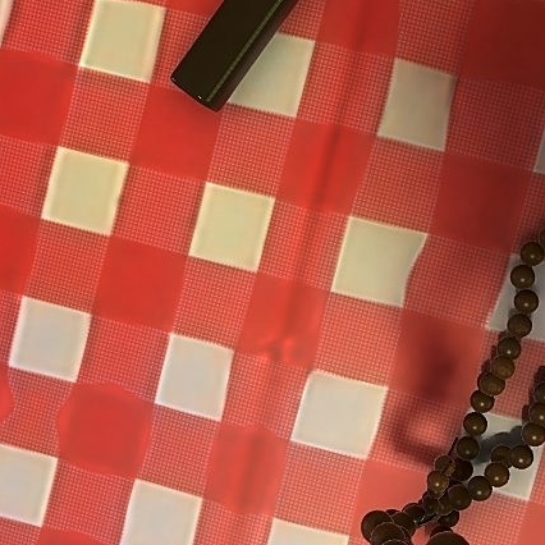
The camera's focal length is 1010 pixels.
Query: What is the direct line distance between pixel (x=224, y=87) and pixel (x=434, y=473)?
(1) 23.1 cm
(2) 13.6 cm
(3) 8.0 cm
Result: 2
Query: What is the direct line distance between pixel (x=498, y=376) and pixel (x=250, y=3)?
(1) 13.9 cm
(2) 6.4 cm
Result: 1
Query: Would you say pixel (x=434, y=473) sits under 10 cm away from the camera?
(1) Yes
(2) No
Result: 2
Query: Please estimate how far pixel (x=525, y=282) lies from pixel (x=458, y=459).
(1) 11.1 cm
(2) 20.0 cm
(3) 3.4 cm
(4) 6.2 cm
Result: 4
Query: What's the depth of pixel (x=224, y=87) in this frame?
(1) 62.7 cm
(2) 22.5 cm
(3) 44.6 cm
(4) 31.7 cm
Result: 4
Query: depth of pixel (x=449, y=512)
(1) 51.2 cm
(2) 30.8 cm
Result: 2
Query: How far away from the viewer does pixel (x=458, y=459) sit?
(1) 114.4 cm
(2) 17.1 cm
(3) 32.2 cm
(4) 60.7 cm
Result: 3
